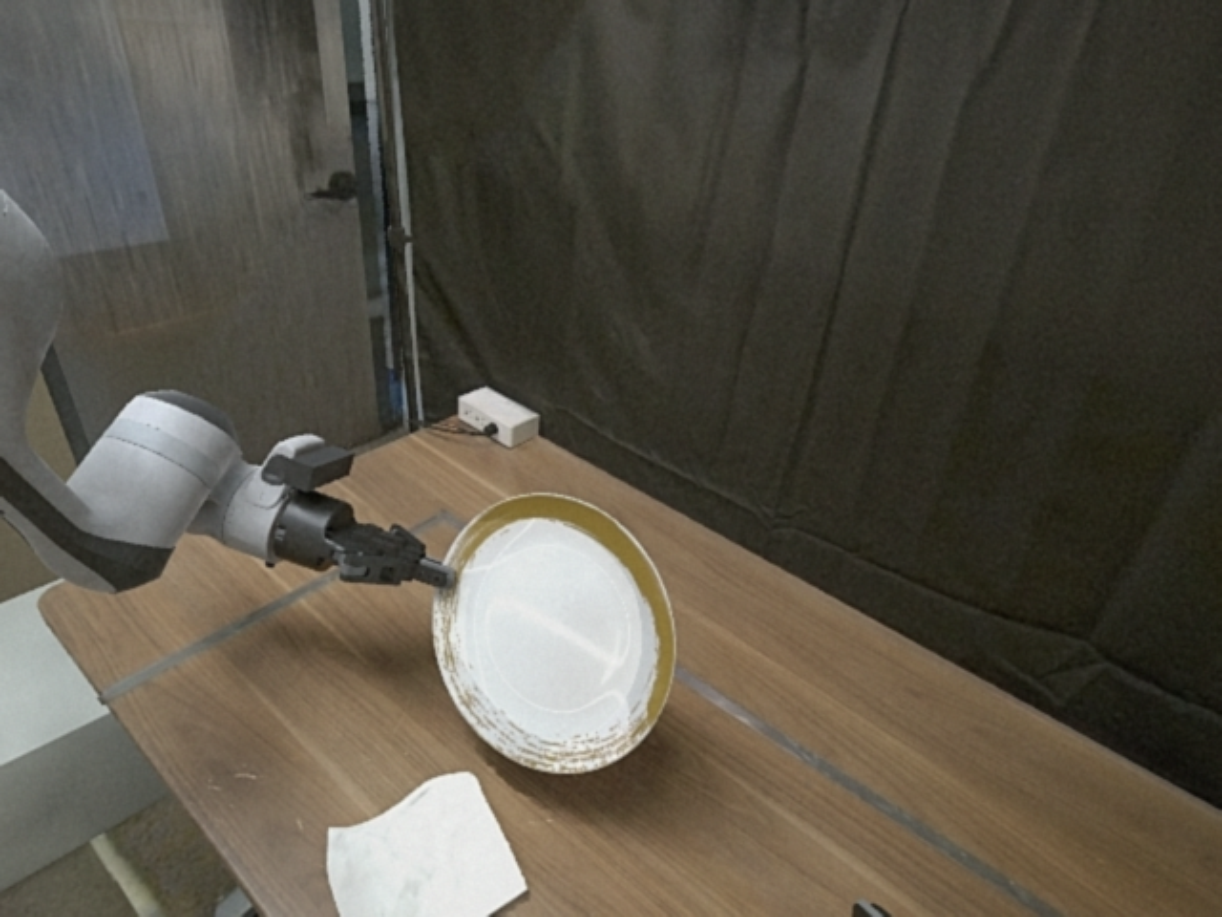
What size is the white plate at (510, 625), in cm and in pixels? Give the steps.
Real size ≈ 26.2 cm
Edge pixels: (509, 498), (598, 767)
Size in pixels = sqrt((598 - 509)^2 + (767 - 498)^2) = 283 px
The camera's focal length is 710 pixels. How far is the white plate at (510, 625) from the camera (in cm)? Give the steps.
Distance = focal length * real size / size in pixels = 710 * 26.2 / 283 = 65.7 cm
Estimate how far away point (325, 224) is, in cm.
226.1
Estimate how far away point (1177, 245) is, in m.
0.668
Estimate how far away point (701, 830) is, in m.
0.709
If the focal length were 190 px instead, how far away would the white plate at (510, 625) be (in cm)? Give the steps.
Distance = focal length * real size / size in pixels = 190 * 26.2 / 283 = 17.6 cm
